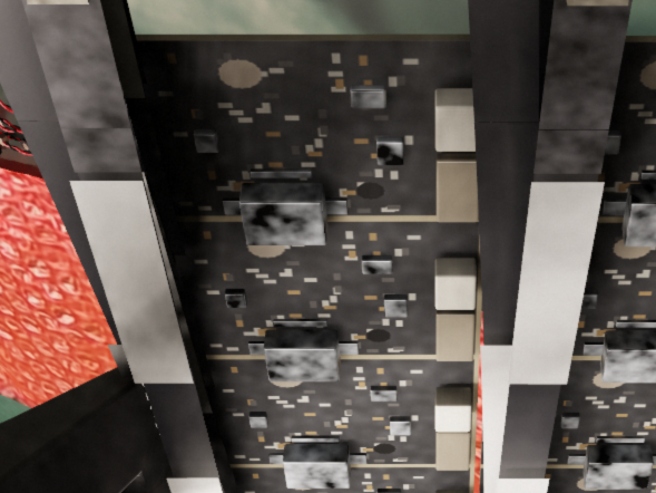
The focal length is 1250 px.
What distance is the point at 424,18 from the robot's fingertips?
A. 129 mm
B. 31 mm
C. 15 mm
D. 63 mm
A
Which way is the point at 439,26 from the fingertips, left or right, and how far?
left 7 mm
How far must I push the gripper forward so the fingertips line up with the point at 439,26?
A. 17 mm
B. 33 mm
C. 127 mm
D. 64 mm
C
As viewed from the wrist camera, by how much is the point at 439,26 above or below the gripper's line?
up 3 mm
